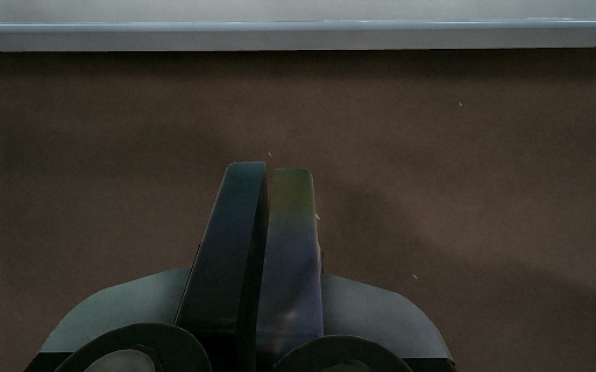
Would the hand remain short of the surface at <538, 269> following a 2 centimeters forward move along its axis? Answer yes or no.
yes
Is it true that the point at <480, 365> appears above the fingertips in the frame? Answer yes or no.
no
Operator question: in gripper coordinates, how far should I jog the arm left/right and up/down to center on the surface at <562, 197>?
right: 0.092 meters, down: 0.022 meters
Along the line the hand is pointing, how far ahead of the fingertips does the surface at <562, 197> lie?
0.046 meters
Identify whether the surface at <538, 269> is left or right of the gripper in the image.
right
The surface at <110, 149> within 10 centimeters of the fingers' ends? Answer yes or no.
yes
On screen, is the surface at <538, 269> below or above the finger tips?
below
